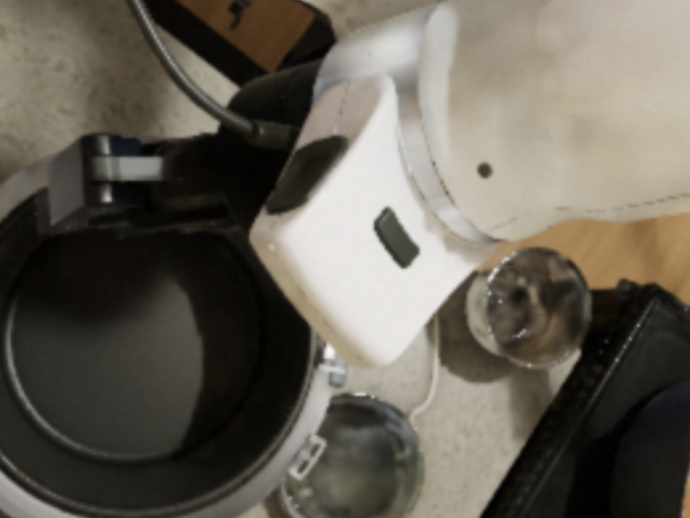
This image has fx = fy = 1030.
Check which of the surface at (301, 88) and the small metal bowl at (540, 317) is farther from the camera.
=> It's the small metal bowl at (540, 317).
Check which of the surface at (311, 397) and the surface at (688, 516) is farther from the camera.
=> It's the surface at (688, 516).
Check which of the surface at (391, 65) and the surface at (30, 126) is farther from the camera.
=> It's the surface at (30, 126).
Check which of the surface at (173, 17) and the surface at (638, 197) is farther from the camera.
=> It's the surface at (173, 17).
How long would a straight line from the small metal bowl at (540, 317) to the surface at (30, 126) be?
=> Approximately 492 millimetres.
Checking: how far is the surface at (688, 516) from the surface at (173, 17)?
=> Estimated: 1196 millimetres.
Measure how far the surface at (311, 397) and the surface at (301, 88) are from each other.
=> 388 millimetres
